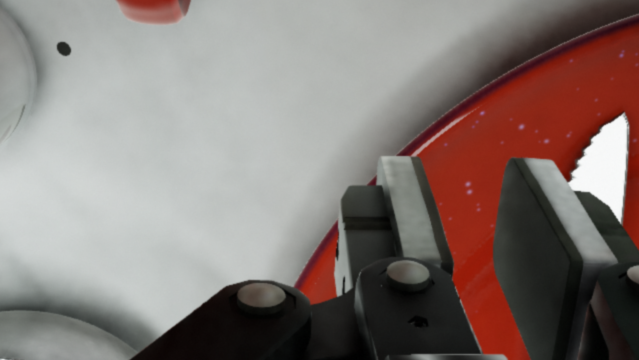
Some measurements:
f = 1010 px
please estimate depth for point 111,61
Reply in plain English.
Answer: Seen from the camera, point 111,61 lies at a depth of 9.8 inches.
Can you tell how far the small steel pot at 54,335 is from the camera? Reply in plain English.
Answer: The distance from the camera to the small steel pot at 54,335 is 10.1 inches.
Checking: how far is point 76,74 from my camera right now? Reply in plain English.
Answer: Point 76,74 appears at a camera distance of 9.9 inches.
Pick the farther one: point 624,253 or point 210,168. Reply in plain English.
Answer: For point 624,253 versus point 210,168, the deeper object is point 210,168.
What's the depth of point 612,201 in this frame? Reply in plain English.
Answer: From the viewpoint of this photo, point 612,201 is 9.6 inches away.
